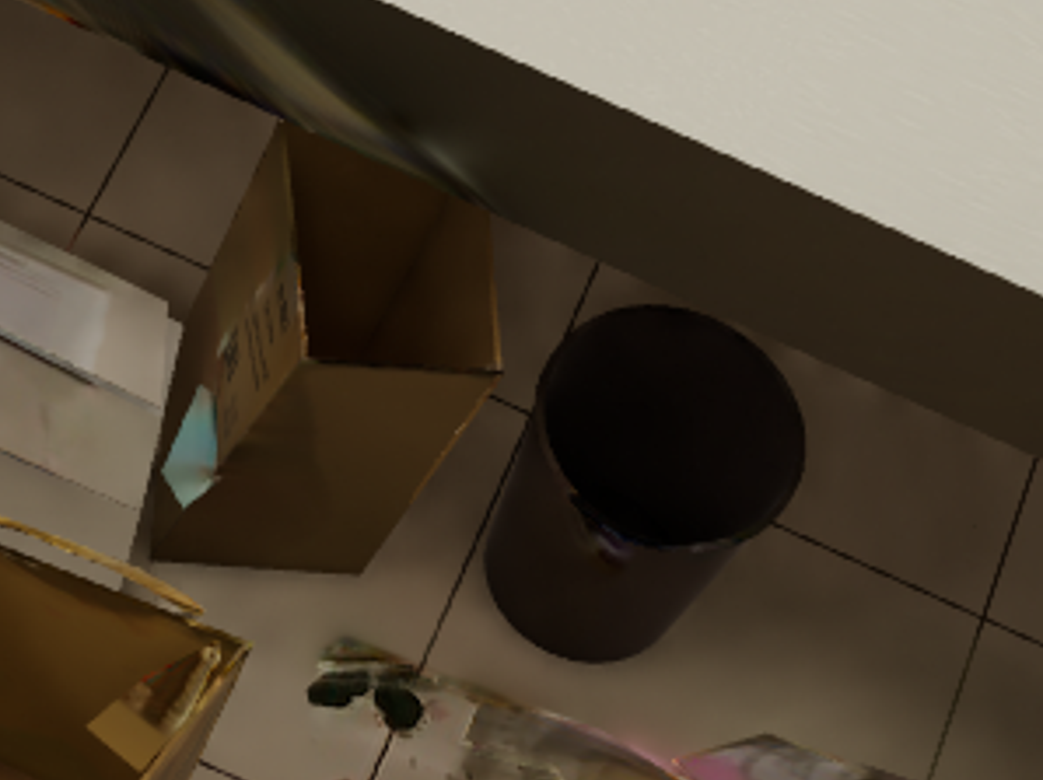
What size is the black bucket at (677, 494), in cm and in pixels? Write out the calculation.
Real span ≈ 37.3 cm
Edge pixels: (497, 606), (753, 342)
Span in pixels = √((753 - 497)² + (606 - 342)²) = 368 px
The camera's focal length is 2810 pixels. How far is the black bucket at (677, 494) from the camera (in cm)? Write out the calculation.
Depth = focal length · real span / span in pixels = 2810 · 37.3 / 368 = 284.8 cm
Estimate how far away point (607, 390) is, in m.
2.769
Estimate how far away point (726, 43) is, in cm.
209.3
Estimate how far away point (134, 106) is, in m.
3.031
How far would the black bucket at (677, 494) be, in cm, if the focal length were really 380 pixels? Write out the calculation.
Depth = focal length · real span / span in pixels = 380 · 37.3 / 368 = 38.5 cm
